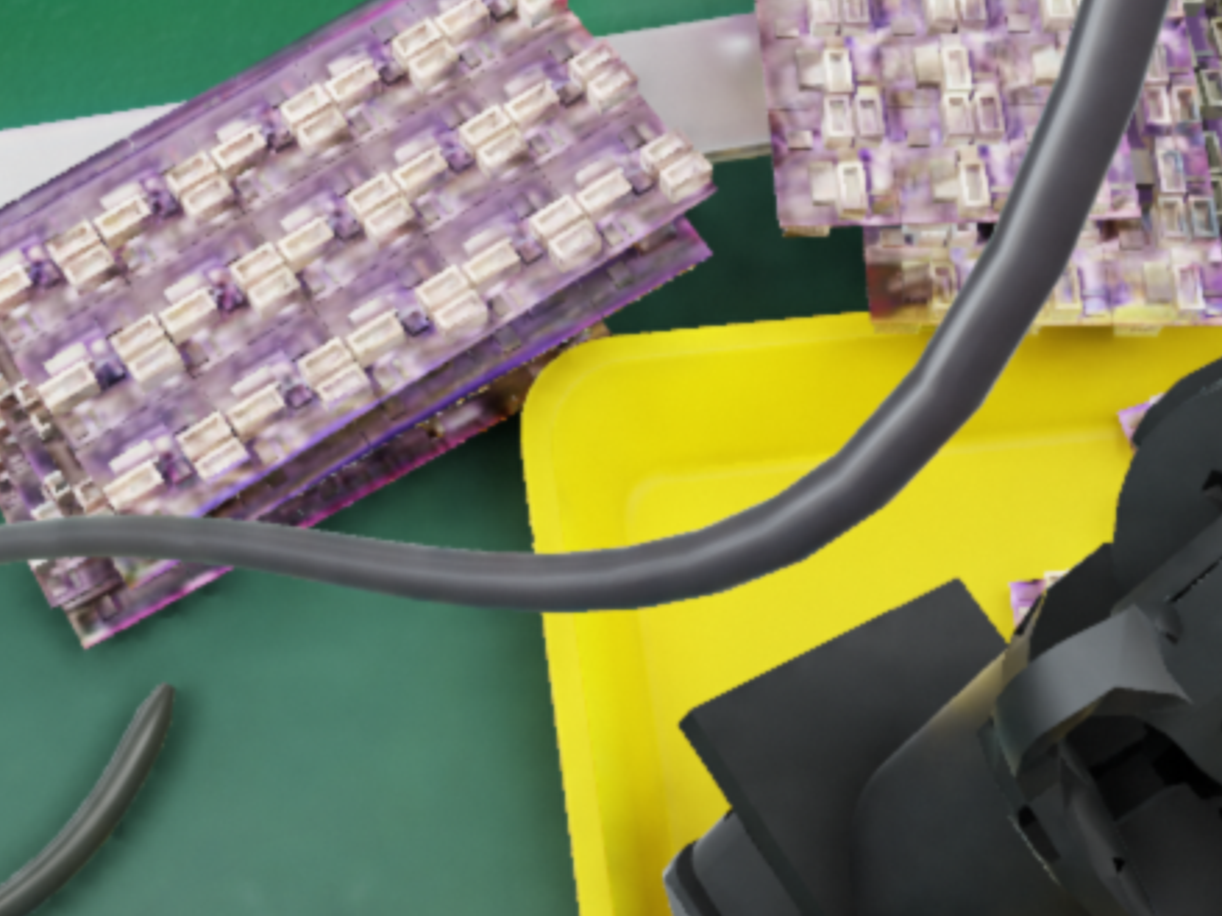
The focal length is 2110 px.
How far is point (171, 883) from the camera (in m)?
0.460
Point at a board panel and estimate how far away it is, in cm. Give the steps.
Location: (379, 135)
Edges: (44, 407), (615, 47)
Span in the image = sqrt((615 - 44)^2 + (407 - 47)^2) = 675 px
Real span: about 14.4 cm
Depth = focal length * real span / span in the image = 2110 * 14.4 / 675 = 45.0 cm
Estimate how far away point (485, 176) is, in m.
0.450
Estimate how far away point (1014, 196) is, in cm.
13.2
